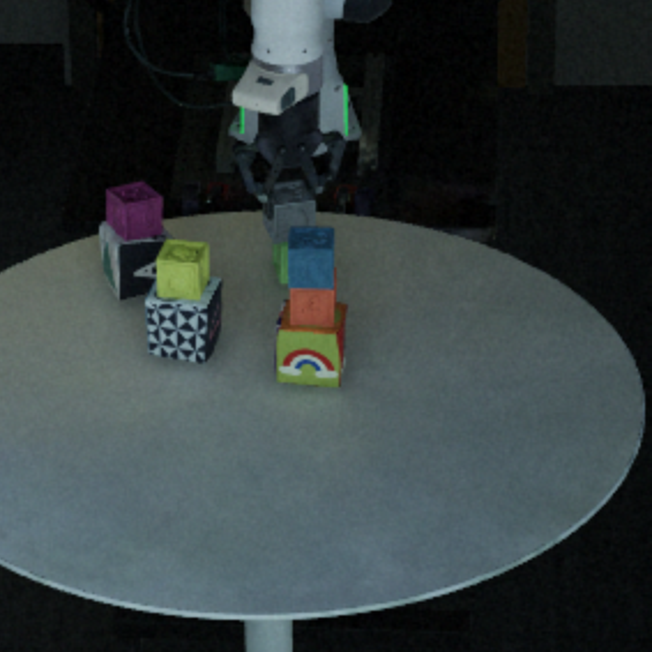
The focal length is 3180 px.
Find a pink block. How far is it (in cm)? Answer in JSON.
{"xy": [132, 201], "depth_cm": 404.9}
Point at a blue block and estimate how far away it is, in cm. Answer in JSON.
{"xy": [314, 249], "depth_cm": 380.4}
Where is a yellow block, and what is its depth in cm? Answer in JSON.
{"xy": [173, 282], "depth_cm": 391.7}
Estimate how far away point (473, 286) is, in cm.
407.7
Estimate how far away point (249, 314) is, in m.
4.046
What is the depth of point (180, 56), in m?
4.838
